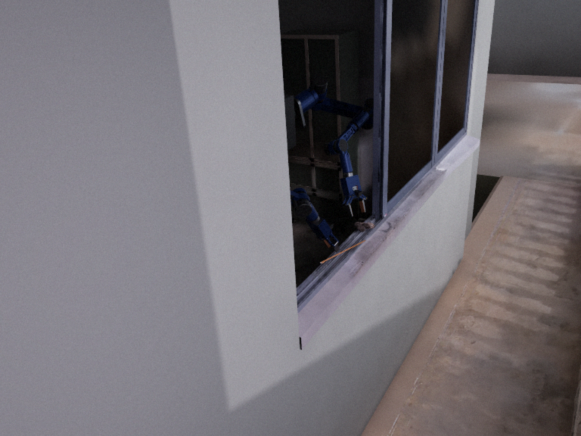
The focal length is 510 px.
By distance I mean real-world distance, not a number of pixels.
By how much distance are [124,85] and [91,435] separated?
2.265ft

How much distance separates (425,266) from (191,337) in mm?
2139

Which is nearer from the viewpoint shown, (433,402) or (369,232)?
(369,232)

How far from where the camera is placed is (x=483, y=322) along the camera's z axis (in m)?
3.35

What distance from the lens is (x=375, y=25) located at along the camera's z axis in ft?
6.98

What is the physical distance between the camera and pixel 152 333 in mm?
1131

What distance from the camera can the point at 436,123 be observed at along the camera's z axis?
300.3 cm

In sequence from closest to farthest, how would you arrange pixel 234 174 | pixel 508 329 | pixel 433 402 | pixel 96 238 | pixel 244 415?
pixel 96 238, pixel 234 174, pixel 244 415, pixel 433 402, pixel 508 329

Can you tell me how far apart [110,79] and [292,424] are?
1.40m

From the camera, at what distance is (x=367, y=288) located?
89.94 inches

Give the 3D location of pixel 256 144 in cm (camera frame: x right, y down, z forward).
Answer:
(-9.0, -19.3, 134.4)

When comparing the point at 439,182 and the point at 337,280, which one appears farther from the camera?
the point at 439,182

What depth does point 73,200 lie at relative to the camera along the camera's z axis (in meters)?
0.90

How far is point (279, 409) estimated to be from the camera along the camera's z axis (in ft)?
5.71

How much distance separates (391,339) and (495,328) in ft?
3.08

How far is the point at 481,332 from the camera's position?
3.26 m

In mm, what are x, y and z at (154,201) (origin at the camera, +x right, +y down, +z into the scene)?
(-282, -34, 1066)
